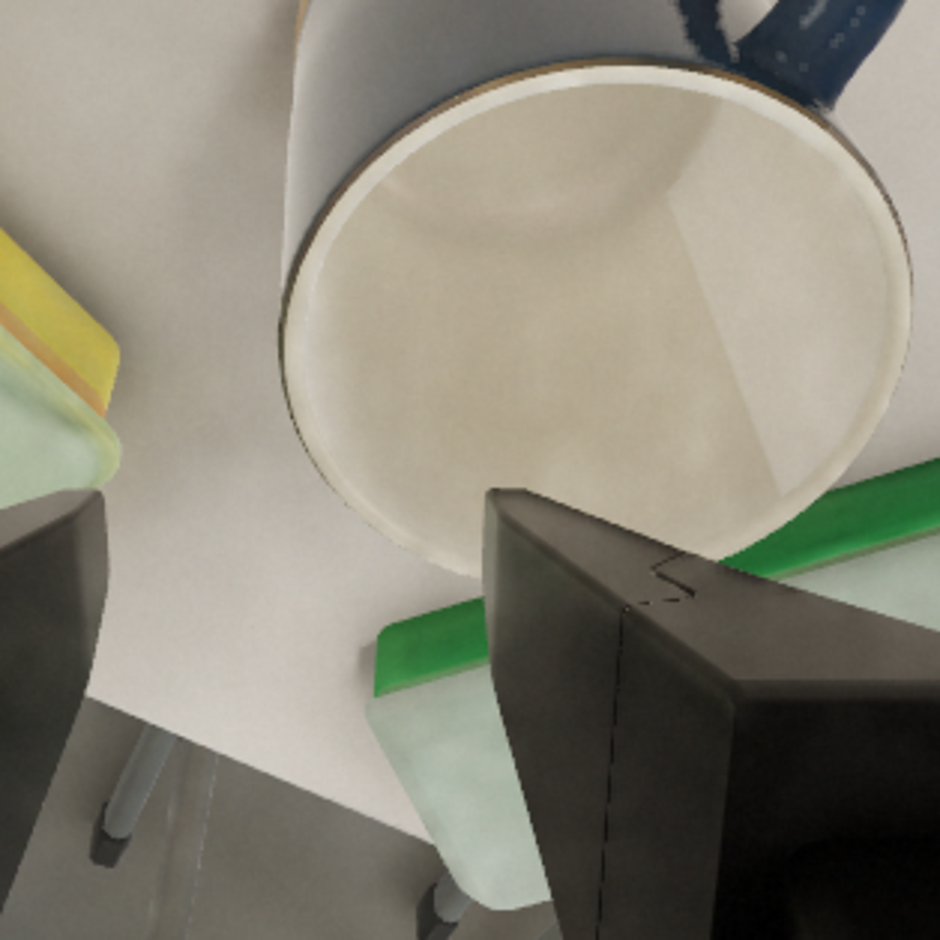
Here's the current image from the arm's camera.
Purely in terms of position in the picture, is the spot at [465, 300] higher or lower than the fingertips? Higher.
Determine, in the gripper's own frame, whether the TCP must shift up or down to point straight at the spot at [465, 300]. down
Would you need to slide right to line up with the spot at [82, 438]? No.
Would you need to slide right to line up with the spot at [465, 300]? Yes.
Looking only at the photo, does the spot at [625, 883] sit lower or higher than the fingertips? Lower.
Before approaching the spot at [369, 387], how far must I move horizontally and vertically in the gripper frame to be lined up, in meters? right: 0.008 and down: 0.017
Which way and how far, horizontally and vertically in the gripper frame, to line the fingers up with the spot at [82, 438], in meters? left: 0.042 and down: 0.045
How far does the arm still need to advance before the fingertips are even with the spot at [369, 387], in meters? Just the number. 0.069
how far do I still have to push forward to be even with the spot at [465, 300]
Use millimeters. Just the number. 113
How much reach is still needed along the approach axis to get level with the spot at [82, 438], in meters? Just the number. 0.108
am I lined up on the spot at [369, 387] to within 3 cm Yes.
